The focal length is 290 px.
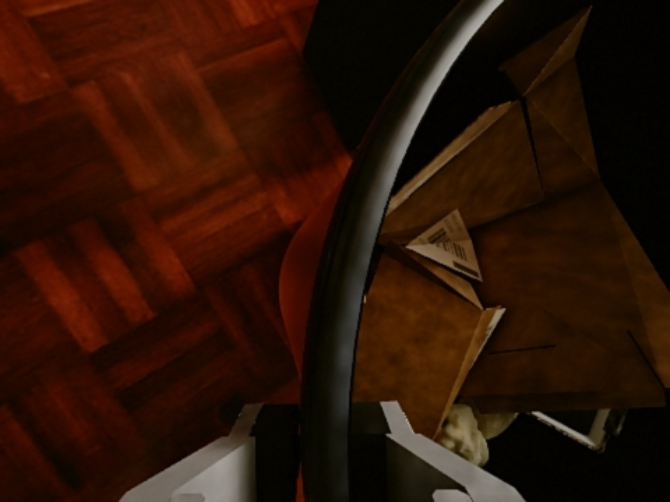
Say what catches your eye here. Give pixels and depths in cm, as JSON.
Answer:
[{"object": "carton", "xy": [552, 280], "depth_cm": 20.9}]

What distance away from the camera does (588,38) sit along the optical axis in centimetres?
14.0

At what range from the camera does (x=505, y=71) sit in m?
0.133

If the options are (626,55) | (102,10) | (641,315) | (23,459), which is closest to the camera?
(626,55)

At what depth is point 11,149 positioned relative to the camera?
27.5cm

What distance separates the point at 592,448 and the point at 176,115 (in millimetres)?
480

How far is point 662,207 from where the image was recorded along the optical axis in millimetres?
211

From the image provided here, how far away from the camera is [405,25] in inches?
9.19

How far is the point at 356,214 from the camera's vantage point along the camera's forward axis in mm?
58

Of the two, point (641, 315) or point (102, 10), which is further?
point (102, 10)

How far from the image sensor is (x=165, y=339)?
0.315 meters

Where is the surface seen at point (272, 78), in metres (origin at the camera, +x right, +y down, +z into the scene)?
(-0.081, -0.218, 0.365)

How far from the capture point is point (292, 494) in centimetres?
6.4

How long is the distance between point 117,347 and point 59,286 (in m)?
0.085

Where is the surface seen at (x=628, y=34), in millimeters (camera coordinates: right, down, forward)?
(132, -98, 139)

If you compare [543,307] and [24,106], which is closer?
[543,307]

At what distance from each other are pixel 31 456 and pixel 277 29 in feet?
1.782

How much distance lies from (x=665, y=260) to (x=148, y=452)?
1.617ft
